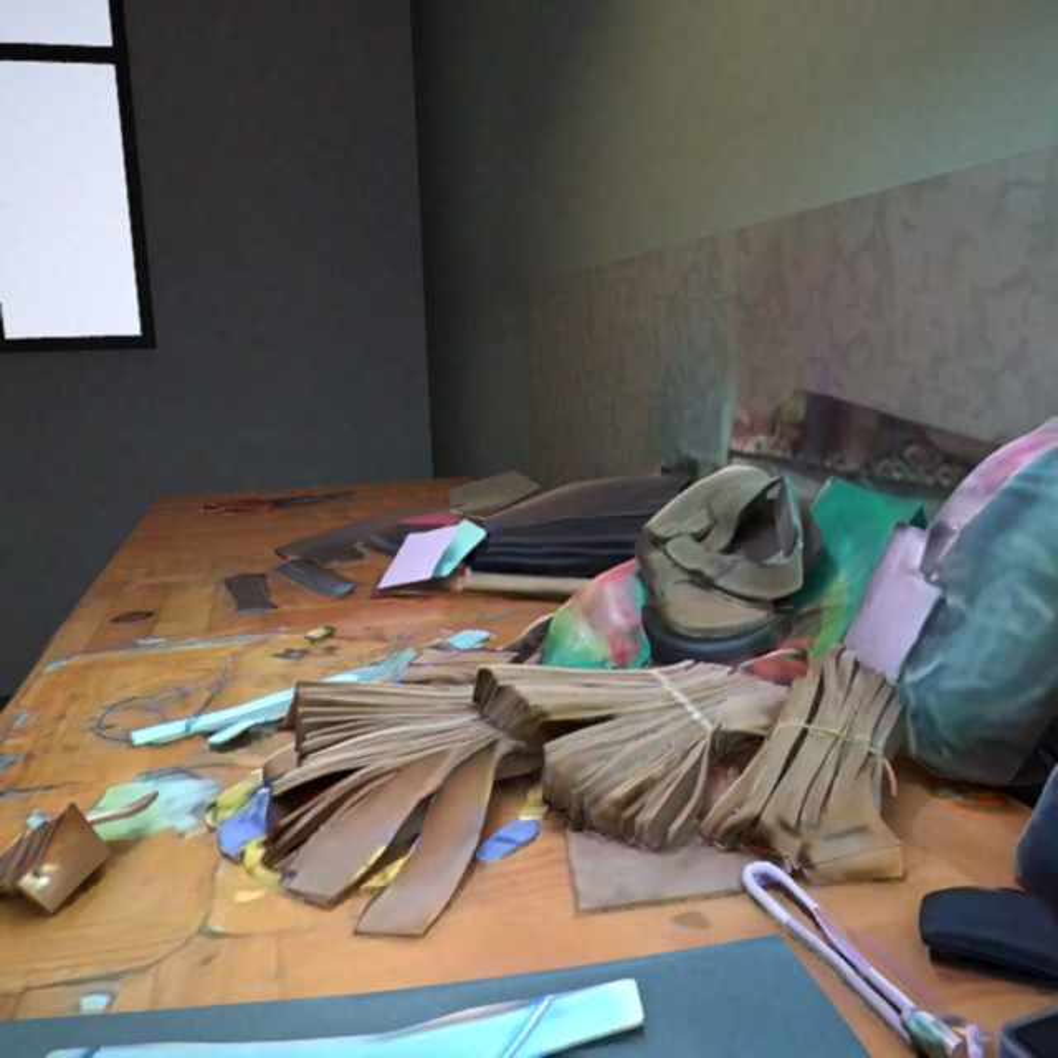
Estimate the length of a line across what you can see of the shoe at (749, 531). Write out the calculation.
Physical size: about 9.2 cm
Endpoints: (695, 578), (795, 493)
Size in pixels = sqrt((795 - 695)^2 + (578 - 493)^2) = 131 px
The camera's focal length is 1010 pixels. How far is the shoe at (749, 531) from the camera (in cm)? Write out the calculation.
Distance = focal length * physical size / size in pixels = 1010 * 9.2 / 131 = 70.9 cm
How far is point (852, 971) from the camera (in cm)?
38.7
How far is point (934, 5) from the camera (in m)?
0.735
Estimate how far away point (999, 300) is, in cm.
69.2
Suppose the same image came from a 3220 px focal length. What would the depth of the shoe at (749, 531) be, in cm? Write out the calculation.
Distance = focal length * physical size / size in pixels = 3220 * 9.2 / 131 = 226.1 cm
